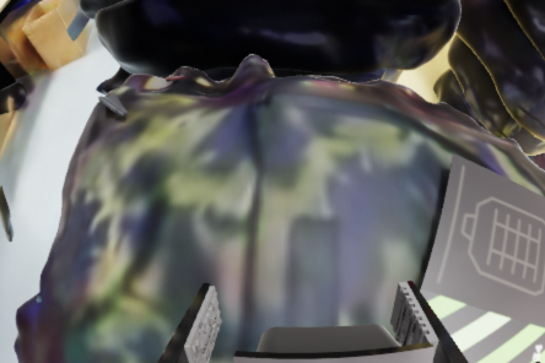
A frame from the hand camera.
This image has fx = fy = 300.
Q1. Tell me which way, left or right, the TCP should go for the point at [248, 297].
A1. Should be left.

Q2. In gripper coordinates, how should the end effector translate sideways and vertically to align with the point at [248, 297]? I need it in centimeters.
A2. The alignment correction needed for the point at [248, 297] in the tool frame is 3.4 centimeters to the left and 2.3 centimeters down.

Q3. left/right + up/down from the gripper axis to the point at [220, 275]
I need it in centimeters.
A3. Shift 5.1 centimeters to the left and 1.3 centimeters down.

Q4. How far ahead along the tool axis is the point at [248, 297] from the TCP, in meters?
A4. Approximately 0.036 meters.

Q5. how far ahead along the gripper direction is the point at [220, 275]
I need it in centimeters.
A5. 4.3 centimeters more.

